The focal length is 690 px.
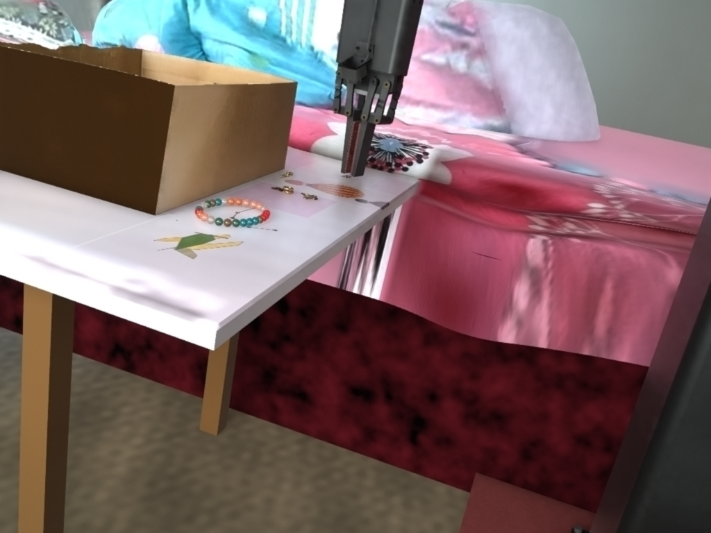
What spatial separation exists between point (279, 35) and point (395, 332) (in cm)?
61.4

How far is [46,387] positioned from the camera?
630mm

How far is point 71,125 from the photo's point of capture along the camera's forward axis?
0.636 m

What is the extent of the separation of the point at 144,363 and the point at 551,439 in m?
0.663

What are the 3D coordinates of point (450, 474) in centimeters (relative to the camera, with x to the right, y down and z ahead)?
(14.3, 31.1, 103.7)

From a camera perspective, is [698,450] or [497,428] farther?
[497,428]

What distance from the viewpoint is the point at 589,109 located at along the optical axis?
1.547m

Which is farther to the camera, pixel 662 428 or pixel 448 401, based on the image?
pixel 448 401

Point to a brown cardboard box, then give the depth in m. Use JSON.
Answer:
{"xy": [101, 141], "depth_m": 0.630}

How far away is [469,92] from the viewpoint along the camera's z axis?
1.407 metres

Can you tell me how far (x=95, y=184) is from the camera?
2.112 ft

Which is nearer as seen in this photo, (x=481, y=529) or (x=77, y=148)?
(x=77, y=148)

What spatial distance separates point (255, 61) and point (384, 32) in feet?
1.559

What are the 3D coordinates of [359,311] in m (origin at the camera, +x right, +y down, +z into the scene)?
(0.006, 0.065, 1.013)

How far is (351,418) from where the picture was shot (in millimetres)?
1065

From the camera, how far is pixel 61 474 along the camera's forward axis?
2.250ft

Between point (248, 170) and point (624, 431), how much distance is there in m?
0.605

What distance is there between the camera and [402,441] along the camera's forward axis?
3.439ft

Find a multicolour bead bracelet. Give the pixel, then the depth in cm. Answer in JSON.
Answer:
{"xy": [228, 223], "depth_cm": 63.4}
